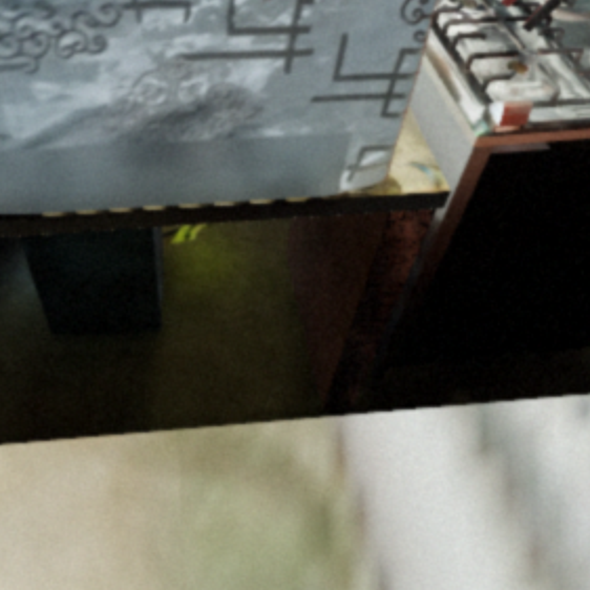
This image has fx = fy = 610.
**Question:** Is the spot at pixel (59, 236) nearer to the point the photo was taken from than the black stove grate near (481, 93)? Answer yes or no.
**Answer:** no

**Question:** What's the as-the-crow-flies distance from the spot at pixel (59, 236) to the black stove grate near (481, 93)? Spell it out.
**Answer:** three feet

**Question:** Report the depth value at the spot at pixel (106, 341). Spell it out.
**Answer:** six feet

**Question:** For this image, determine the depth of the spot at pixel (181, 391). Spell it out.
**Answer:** six feet

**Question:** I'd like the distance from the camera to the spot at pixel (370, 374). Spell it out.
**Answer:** six feet

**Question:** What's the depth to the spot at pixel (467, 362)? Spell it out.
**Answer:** six feet

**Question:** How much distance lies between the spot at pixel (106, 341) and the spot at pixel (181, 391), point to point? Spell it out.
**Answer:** one foot

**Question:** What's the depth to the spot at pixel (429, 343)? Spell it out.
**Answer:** six feet

